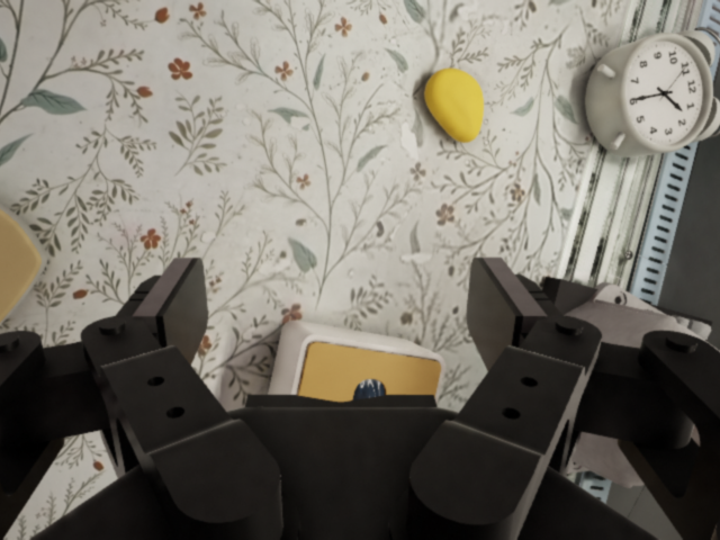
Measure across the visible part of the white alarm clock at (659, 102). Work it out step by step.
Physical span ~ 10.4 cm
Endpoints: (650, 34), (667, 152)
Span in the image = sqrt((667 - 650)**2 + (152 - 34)**2) = 119 px
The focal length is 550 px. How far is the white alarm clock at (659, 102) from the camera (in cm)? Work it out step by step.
Depth = focal length * physical span / span in the image = 550 * 10.4 / 119 = 48.1 cm
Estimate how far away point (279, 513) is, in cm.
6.2
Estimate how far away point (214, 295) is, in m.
0.432
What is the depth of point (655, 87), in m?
0.496
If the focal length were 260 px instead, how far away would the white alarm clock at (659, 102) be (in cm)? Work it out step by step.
Depth = focal length * physical span / span in the image = 260 * 10.4 / 119 = 22.7 cm
